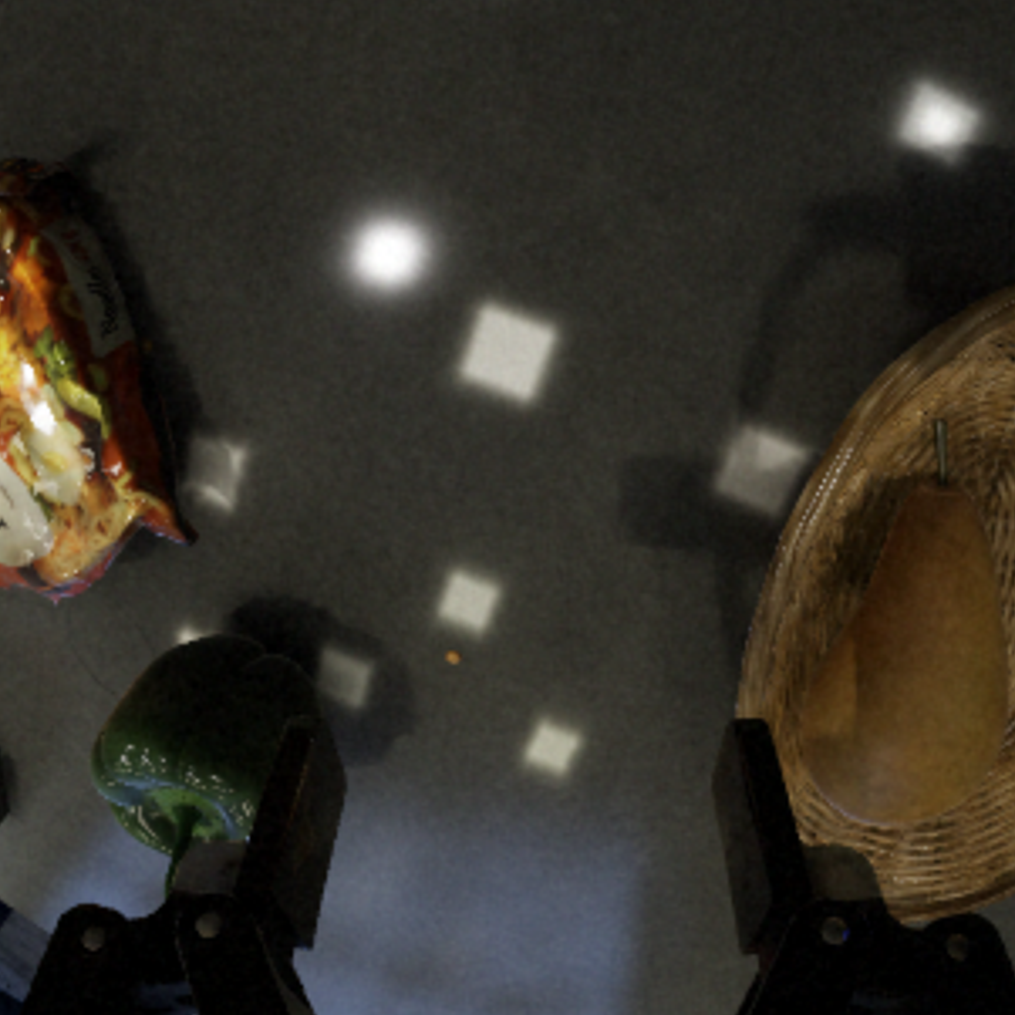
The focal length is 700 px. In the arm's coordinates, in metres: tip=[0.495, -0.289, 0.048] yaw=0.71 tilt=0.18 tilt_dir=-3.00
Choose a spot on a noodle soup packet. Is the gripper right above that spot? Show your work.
Noodle soup packet: at (65, 416)
Going straight down, the gripper lands at: (582, 499)
Gap right in the picture: about -0.166 m
Gap up in the picture: about 0.036 m
Picture right, in the arm's axes = (cos(yaw), sin(yaw)) = (cos(0.71), sin(0.71)) = (0.758, 0.652)
Picture up, in the arm's axes = (-sin(yaw), cos(yaw)) = (-0.652, 0.758)
Move = gap right * picture right + gap up * picture up = -0.166 * (0.758, 0.652) + 0.036 * (-0.652, 0.758) = (-0.149, -0.081) m
Goal = tip + move = (0.495, -0.289) + (-0.149, -0.081) = (0.346, -0.370) m
Length of the move = sqrt((-0.149)^2 + (-0.081)^2) = 0.170 m
Lined up (within 0.02 m)? 0.170 >= 0.02, so no
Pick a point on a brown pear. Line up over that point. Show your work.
Brown pear: at (895, 659)
Going straight down, the gripper lands at: (582, 499)
Gap right in the picture: about 0.089 m
Gap up in the picture: about -0.016 m
Picture right, in the arm's axes = (cos(yaw), sin(yaw)) = (cos(0.71), sin(0.71)) = (0.758, 0.652)
Picture up, in the arm's axes = (-sin(yaw), cos(yaw)) = (-0.652, 0.758)
Move = gap right * picture right + gap up * picture up = 0.089 * (0.758, 0.652) + (-0.016) * (-0.652, 0.758) = (0.078, 0.046) m
Goal = tip + move = (0.495, -0.289) + (0.078, 0.046) = (0.573, -0.243) m
Length of the move = sqrt(0.078^2 + 0.046^2) = 0.091 m
Lined up before moving (within 0.02 m)? 0.091 >= 0.02, so no
